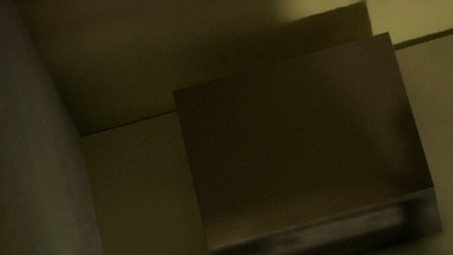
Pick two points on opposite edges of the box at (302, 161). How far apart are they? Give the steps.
Physical size: about 26.0 cm
Edges: (194, 191), (417, 131)
Size in pixels = sqrt((417 - 194)^2 + (191 - 131)^2) = 231 px
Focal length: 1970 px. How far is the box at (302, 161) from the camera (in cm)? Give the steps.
Depth = focal length * physical size / size in pixels = 1970 * 26.0 / 231 = 221.7 cm
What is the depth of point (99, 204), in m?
2.369
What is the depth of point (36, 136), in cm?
206.6
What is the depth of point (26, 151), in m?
1.973
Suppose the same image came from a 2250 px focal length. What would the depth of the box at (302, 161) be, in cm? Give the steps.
Depth = focal length * physical size / size in pixels = 2250 * 26.0 / 231 = 253.2 cm
